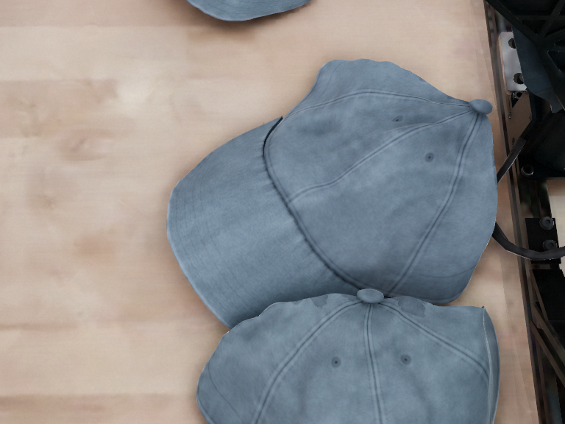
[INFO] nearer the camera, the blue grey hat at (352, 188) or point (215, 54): the blue grey hat at (352, 188)
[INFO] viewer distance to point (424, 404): 45 cm
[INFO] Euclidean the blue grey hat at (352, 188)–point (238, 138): 11 cm
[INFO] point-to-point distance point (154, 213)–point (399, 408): 22 cm
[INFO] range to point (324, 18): 62 cm
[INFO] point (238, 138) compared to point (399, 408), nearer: point (399, 408)
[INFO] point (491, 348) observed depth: 52 cm
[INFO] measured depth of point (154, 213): 56 cm
